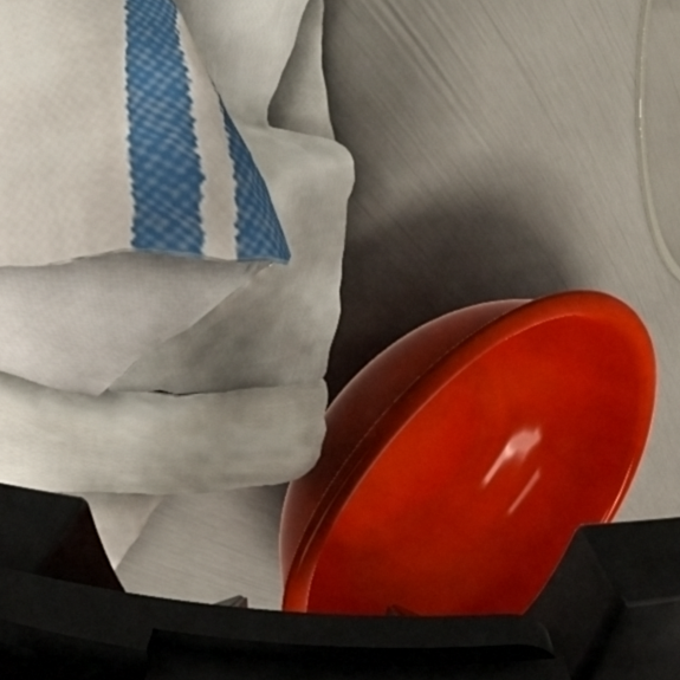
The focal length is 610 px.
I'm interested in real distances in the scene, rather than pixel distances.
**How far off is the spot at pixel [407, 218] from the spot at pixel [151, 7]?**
12.5cm.

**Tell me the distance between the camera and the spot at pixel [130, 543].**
14.8cm.

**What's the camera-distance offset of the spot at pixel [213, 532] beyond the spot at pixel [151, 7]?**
12.2cm.

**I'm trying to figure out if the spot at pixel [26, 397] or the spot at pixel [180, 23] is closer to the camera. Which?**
The spot at pixel [180, 23].

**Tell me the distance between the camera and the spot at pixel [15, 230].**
7.8cm.

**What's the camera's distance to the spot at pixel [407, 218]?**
19.5cm.

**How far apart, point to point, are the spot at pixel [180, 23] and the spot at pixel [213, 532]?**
17.0cm.

